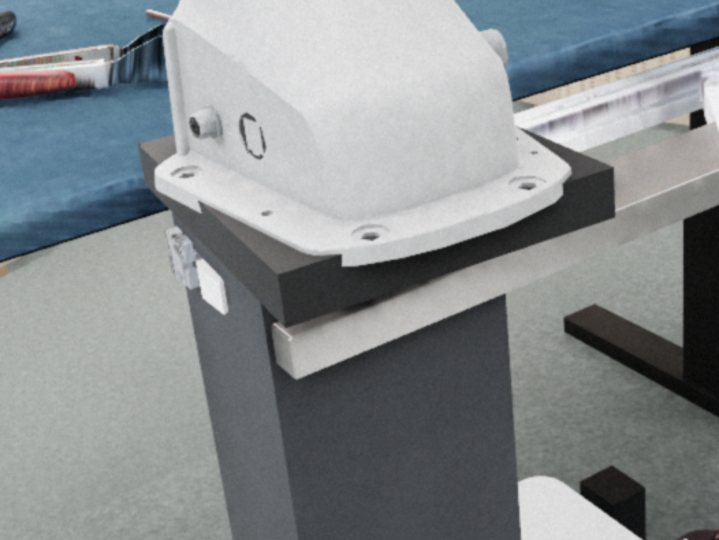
Measured from the camera, the closer of point (423, 228) and point (412, 287) is point (423, 228).
The estimated distance from point (391, 183) to point (308, 461) is 0.18 m.
As the crow flies, point (412, 287) to point (418, 461) is 0.11 m.
The distance between the lens and point (208, 352) is 0.67 m.
The straight-line distance between point (423, 228) and point (71, 390) is 1.48 m.
The camera sees point (391, 183) at a depth of 0.48 m.
As for point (71, 390) and point (308, 461), the farther away is point (71, 390).
The distance from the camera to point (418, 461) is 0.63 m.
